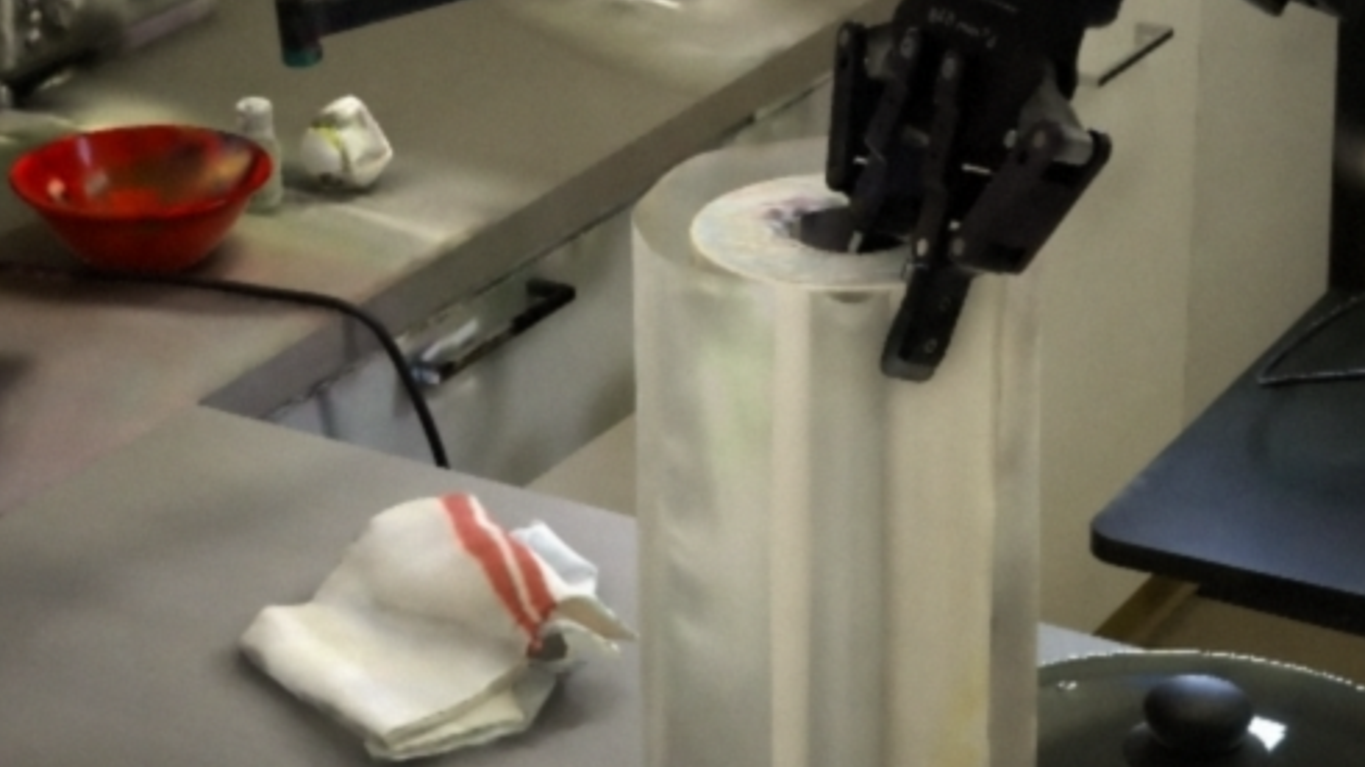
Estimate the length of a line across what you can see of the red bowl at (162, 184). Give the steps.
Physical size ≈ 14.4 cm
Edge pixels: (20, 198), (249, 198)
Size in pixels = 249 - 20 = 229 px
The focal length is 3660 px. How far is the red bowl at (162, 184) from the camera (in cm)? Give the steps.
Distance = focal length * physical size / size in pixels = 3660 * 14.4 / 229 = 230.1 cm
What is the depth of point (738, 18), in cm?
282.4
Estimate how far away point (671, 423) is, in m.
1.220
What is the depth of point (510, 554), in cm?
182.7
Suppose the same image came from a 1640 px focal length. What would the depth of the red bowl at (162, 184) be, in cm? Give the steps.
Distance = focal length * physical size / size in pixels = 1640 * 14.4 / 229 = 103.1 cm
